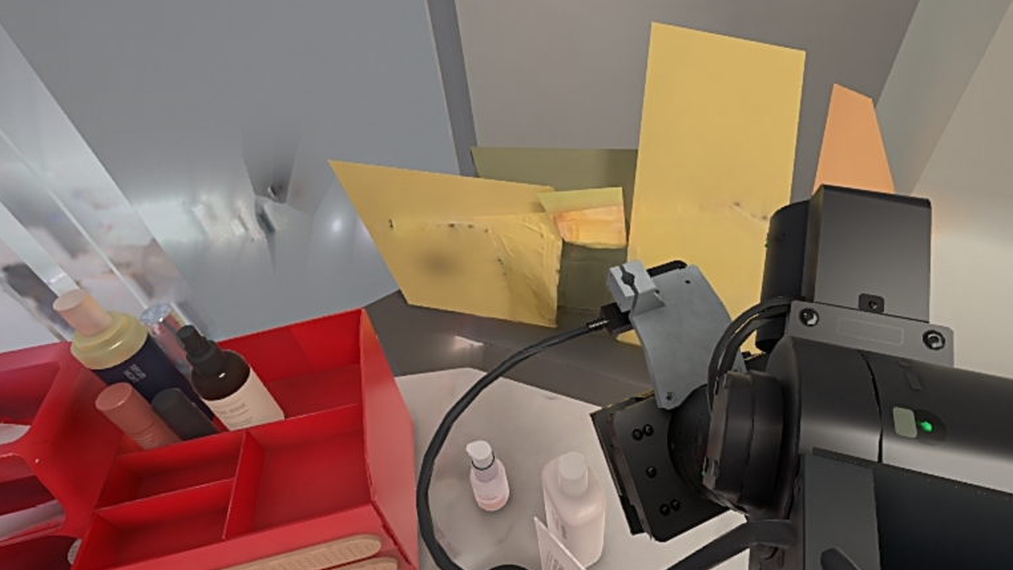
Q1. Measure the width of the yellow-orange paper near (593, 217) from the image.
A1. Approximately 4 in.

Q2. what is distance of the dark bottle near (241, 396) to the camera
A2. Roughly 18 in from the viewpoint.

